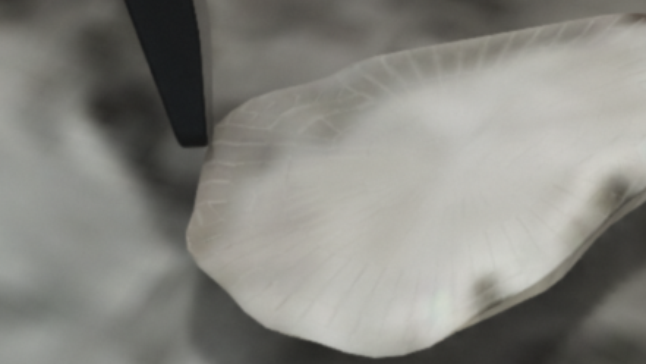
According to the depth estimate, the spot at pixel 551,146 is 526 mm from the camera.
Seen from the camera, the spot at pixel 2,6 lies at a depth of 599 mm.
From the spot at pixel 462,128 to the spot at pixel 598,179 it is 21 mm.
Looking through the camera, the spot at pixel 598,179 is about 523 mm away.
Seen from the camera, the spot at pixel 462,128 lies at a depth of 533 mm.
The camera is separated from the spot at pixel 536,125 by 529 mm.
